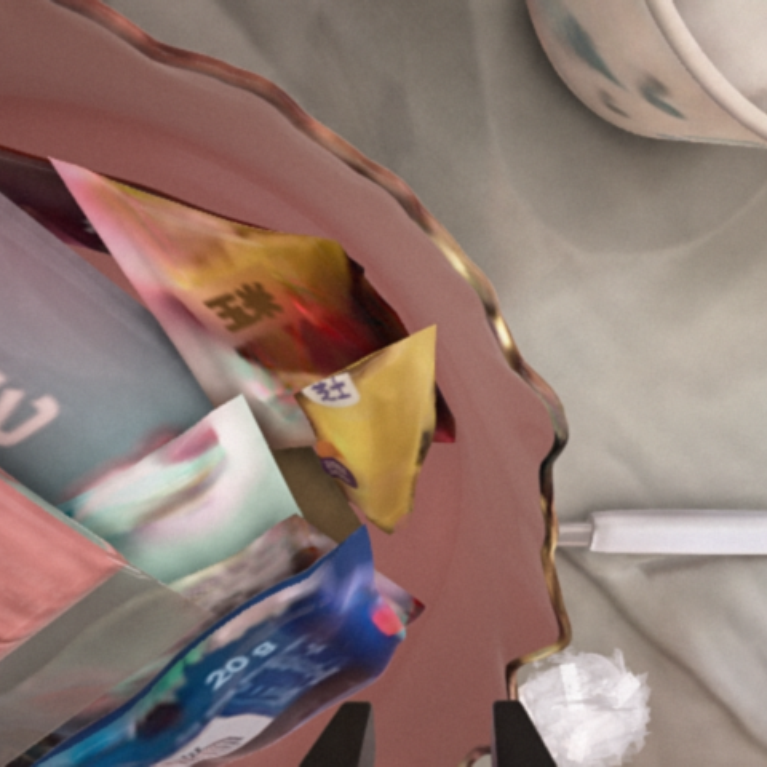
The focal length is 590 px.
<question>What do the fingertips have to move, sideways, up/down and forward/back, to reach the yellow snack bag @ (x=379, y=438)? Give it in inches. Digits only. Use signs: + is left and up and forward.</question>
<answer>[+0.6, +0.5, +2.7]</answer>
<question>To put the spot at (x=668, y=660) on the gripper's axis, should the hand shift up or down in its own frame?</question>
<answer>down</answer>
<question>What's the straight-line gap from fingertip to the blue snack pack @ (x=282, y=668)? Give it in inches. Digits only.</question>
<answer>3.0</answer>
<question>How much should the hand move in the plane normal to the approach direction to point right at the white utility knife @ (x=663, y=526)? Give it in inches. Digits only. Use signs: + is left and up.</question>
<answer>[-3.0, -1.6]</answer>
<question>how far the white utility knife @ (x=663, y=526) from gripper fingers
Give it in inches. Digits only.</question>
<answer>5.6</answer>
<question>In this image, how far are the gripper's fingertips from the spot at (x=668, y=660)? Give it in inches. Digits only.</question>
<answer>7.5</answer>
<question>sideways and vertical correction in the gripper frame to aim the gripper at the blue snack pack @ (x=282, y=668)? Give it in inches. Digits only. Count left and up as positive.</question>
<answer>[+1.6, -1.6]</answer>
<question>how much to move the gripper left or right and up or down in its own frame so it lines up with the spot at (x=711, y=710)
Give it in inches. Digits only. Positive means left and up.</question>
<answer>[-4.5, -5.7]</answer>
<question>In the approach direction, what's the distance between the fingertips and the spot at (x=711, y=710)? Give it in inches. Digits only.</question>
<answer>5.1</answer>
